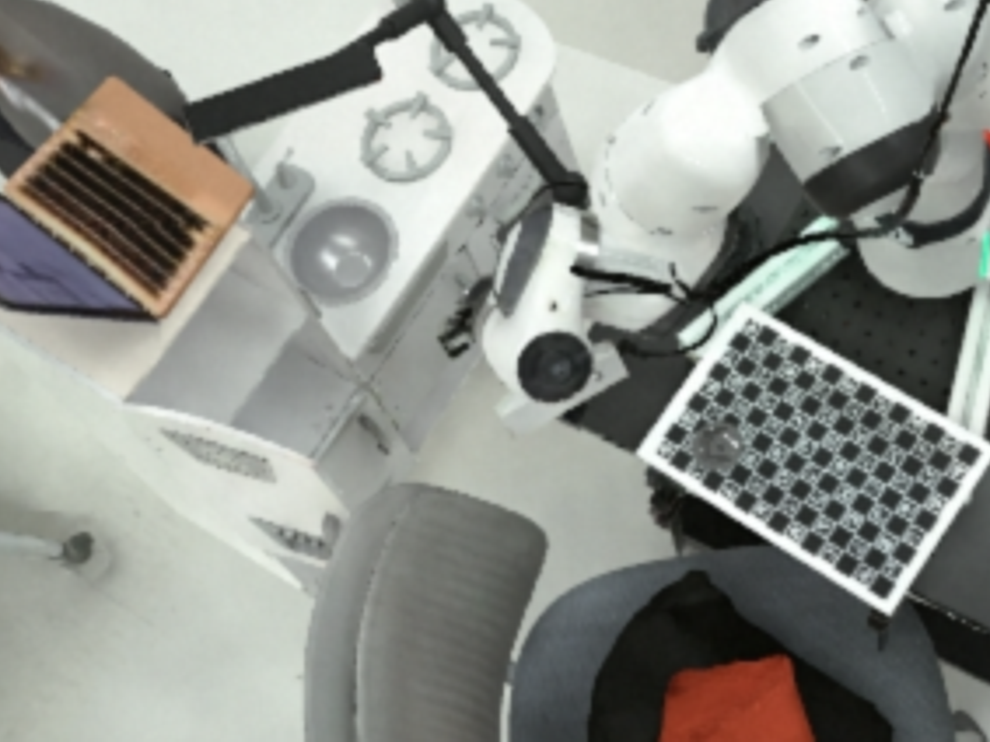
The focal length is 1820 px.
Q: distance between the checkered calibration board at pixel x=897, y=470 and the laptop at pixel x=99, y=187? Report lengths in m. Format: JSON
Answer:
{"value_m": 0.98}
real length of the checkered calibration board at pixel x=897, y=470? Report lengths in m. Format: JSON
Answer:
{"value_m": 0.30}
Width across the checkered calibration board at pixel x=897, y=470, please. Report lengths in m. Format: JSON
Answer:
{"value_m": 0.20}
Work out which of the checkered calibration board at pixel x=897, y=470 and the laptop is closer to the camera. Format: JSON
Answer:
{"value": "checkered calibration board"}
